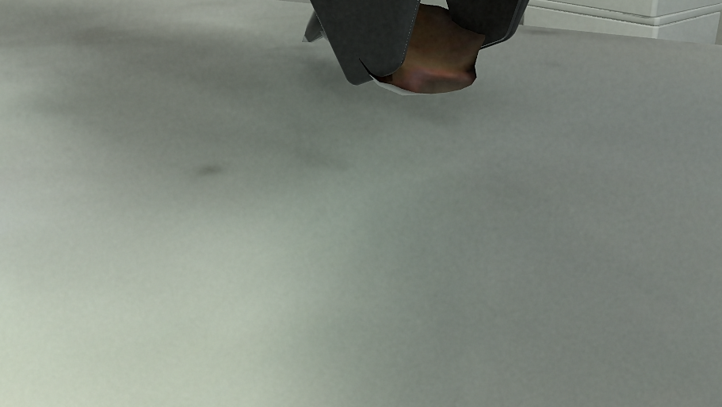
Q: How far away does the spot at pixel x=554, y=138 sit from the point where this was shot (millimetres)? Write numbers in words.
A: One hundred fifty-two millimetres
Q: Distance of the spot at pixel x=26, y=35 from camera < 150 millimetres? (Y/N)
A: N
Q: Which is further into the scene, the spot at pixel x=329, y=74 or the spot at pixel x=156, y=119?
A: The spot at pixel x=329, y=74
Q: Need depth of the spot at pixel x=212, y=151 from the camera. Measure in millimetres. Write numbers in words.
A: One hundred forty-nine millimetres
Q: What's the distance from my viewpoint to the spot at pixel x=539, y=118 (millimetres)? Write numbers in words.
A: One hundred sixty-four millimetres
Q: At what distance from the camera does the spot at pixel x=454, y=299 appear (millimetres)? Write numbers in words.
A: Ninety-seven millimetres
